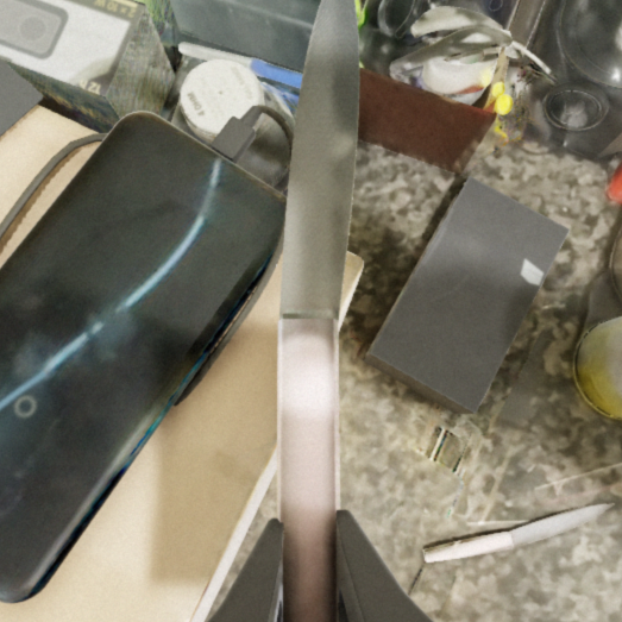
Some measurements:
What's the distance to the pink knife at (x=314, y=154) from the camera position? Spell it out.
thirteen centimetres
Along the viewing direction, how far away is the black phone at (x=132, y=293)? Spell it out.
sixteen centimetres
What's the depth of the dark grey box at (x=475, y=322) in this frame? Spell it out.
forty-two centimetres
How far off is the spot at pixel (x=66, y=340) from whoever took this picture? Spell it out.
fifteen centimetres
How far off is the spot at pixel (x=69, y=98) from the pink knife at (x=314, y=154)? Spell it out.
forty-two centimetres
